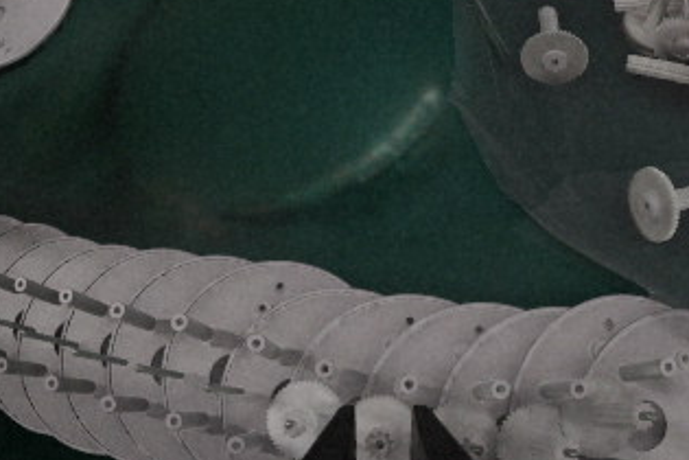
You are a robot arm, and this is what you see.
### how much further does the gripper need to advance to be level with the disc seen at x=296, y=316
about 4.1 centimeters

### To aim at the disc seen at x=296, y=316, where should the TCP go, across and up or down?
left: 2.3 centimeters, then up: 0.4 centimeters

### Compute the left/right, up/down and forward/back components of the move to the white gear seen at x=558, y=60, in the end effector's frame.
right: 5.3 centimeters, then up: 7.0 centimeters, then forward: 7.9 centimeters

